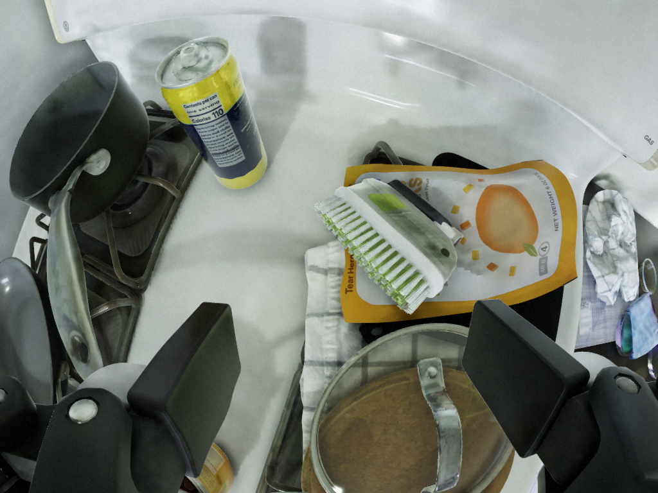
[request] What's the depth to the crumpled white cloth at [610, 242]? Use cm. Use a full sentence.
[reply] The range from the camera to the crumpled white cloth at [610, 242] is 39.8 cm.
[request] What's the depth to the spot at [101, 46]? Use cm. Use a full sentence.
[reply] The range from the camera to the spot at [101, 46] is 26.2 cm.
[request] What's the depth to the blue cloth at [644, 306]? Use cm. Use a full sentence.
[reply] The range from the camera to the blue cloth at [644, 306] is 37.5 cm.
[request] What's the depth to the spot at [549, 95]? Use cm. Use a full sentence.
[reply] The range from the camera to the spot at [549, 95] is 16.2 cm.
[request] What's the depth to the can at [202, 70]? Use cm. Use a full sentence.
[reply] The range from the camera to the can at [202, 70] is 14.3 cm.
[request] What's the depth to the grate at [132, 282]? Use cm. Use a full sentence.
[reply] The range from the camera to the grate at [132, 282] is 23.2 cm.
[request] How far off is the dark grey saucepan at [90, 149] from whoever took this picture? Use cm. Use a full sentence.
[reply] The estimated depth of the dark grey saucepan at [90, 149] from the camera is 16.7 cm.
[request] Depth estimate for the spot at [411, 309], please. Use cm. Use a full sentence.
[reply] The camera depth at the spot at [411, 309] is 17.0 cm.
